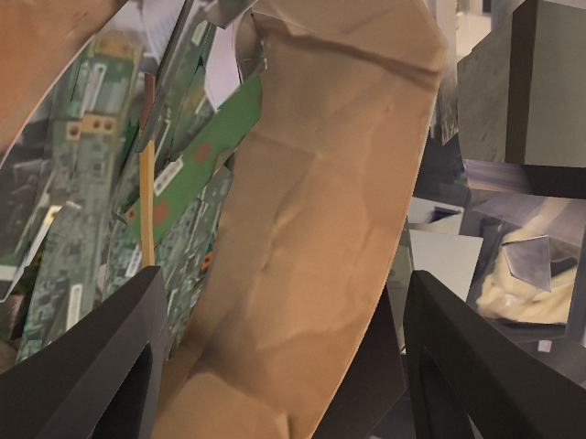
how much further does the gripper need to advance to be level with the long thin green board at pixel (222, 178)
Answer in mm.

260

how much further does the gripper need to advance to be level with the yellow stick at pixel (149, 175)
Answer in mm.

210

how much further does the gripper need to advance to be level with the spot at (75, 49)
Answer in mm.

73

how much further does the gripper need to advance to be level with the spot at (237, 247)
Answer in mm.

265

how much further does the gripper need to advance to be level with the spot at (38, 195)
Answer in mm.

172

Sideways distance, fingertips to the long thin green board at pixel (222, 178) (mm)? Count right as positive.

-46

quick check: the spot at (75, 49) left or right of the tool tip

left

